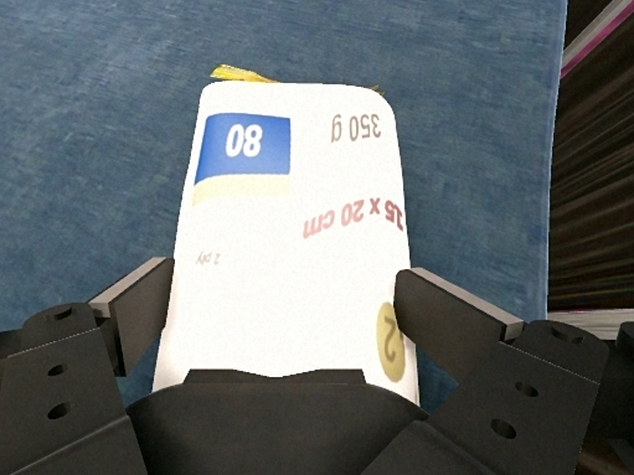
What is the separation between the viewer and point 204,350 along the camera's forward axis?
0.09m

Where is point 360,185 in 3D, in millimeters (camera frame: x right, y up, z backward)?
(16, 21, -113)

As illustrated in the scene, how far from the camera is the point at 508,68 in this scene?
0.660 ft

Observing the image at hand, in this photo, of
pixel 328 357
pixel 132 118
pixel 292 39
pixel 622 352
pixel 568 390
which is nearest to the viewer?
pixel 568 390

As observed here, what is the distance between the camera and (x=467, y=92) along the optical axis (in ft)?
0.63

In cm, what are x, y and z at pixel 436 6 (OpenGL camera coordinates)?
(8.9, 17.5, -21.6)

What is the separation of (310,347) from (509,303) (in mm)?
114

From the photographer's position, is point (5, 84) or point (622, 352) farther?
point (5, 84)

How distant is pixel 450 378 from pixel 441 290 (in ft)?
0.27

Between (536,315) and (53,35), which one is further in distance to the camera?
(53,35)

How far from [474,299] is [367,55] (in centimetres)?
18.7

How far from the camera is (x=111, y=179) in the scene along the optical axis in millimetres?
158

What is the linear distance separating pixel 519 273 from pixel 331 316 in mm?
117

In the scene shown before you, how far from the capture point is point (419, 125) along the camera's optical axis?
18.3 cm

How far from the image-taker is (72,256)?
0.14 meters

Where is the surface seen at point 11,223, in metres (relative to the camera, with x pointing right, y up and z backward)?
(-0.169, 0.008, -0.147)

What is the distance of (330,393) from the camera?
4.6cm

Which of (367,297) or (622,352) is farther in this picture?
(367,297)

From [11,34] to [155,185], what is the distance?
6.80 inches

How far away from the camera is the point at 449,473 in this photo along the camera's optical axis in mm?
28

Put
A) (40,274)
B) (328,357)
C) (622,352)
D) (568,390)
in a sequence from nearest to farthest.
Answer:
(568,390) → (622,352) → (328,357) → (40,274)

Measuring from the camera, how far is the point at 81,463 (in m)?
0.03

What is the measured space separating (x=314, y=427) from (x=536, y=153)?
209 millimetres
